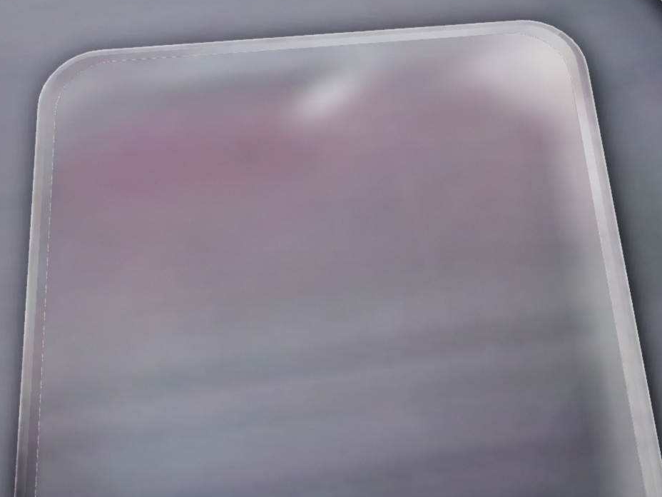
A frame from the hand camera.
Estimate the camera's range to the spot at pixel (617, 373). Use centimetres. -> I'd say 13.4 cm.
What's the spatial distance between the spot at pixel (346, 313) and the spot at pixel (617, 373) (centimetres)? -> Estimated: 3.5 cm.
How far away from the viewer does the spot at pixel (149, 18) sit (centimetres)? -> 17.3 cm, roughly.
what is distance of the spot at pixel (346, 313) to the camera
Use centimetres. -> The depth is 13.9 cm.
